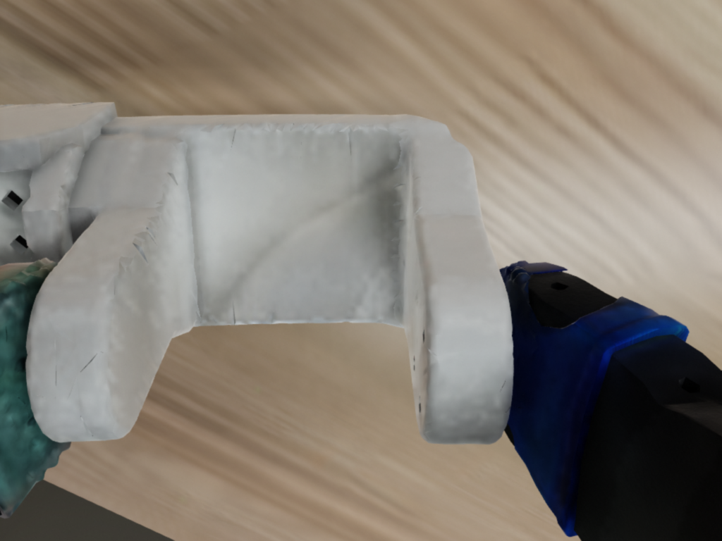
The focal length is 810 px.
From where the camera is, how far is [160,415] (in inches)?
9.18

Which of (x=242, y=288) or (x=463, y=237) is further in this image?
(x=242, y=288)

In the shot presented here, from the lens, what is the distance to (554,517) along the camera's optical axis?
255mm

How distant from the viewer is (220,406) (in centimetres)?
23.1

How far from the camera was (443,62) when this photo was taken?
0.180 metres

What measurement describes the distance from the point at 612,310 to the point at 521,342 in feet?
0.046

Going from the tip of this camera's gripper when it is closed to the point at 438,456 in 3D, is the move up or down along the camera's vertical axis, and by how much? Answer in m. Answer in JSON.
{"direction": "down", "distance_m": 0.053}

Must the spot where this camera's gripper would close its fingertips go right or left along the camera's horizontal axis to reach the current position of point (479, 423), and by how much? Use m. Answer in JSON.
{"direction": "right", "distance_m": 0.024}

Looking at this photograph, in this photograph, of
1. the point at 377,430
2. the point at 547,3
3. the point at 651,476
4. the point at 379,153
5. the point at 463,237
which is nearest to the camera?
the point at 651,476

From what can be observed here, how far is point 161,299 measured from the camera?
11.8 centimetres

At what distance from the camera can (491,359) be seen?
0.300 ft

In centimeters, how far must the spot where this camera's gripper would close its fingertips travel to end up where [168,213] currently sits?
2.2

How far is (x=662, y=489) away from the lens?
79 mm

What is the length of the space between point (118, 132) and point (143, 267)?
1.30 inches

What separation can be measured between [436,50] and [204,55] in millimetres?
51

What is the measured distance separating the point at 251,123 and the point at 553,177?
89 mm

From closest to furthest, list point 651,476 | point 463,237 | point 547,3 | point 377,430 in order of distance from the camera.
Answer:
point 651,476 < point 463,237 < point 547,3 < point 377,430

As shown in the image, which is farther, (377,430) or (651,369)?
(377,430)

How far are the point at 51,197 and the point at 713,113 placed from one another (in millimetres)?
145

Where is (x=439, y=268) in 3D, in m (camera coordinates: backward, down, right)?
(-0.099, 0.000, 0.010)

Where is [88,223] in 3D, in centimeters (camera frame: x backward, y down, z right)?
(-11.9, -0.7, -4.0)

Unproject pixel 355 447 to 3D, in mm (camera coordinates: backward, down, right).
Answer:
(-239, 52, -2)

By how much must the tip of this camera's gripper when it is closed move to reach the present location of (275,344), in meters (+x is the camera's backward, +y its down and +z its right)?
(-0.104, 0.017, -0.013)

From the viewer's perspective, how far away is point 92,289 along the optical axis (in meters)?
0.094

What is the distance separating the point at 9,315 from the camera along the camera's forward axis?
0.093 meters

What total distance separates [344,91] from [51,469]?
0.147 meters

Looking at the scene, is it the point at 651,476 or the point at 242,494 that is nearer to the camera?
the point at 651,476
